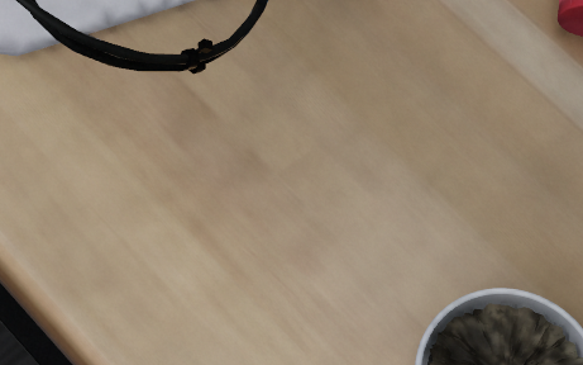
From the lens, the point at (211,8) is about 773 mm away.
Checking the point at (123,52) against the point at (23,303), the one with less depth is the point at (123,52).
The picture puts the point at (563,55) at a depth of 771 mm.
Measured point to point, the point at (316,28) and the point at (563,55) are 129 mm apart.
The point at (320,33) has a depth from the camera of 771 mm.
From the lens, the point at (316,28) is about 771 mm away.
